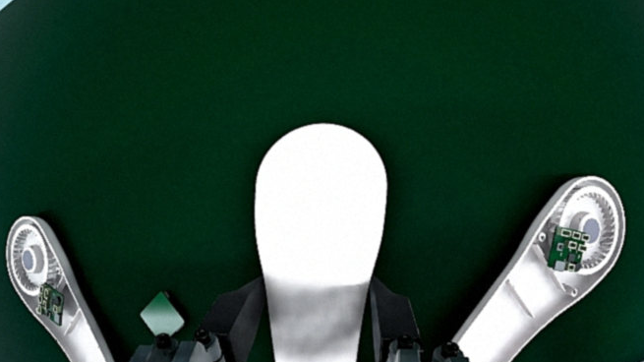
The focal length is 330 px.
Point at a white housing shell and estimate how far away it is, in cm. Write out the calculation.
Location: (314, 354)
Endpoints: (261, 264), (372, 270)
Size in the image = sqrt((372 - 261)**2 + (270 - 264)**2) = 111 px
Actual size ~ 4.9 cm
Depth = focal length * actual size / size in the image = 330 * 4.9 / 111 = 14.6 cm
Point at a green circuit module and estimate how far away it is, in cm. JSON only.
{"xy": [570, 239], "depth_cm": 15.2}
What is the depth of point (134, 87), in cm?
17.7
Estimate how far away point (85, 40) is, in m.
0.18
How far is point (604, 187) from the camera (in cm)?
15.6
